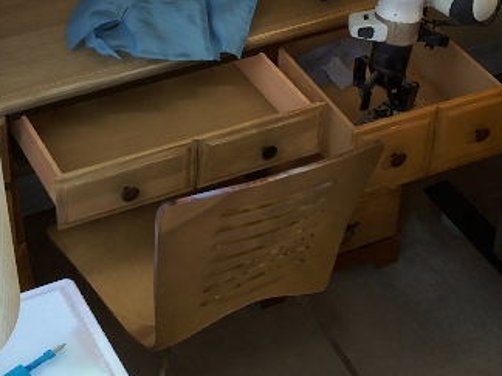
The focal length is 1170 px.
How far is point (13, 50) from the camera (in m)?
2.15
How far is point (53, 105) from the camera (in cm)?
209.3
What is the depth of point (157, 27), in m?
2.17
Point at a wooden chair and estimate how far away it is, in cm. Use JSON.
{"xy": [202, 256], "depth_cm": 186.3}
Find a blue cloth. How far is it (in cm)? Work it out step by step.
Location: (183, 13)
Endpoints: (74, 8), (255, 8)
Span in pixels = 255 - 74 = 181 px
Physical span ≈ 34.6 cm
Depth = focal length * physical span / span in pixels = 1170 * 34.6 / 181 = 223.7 cm
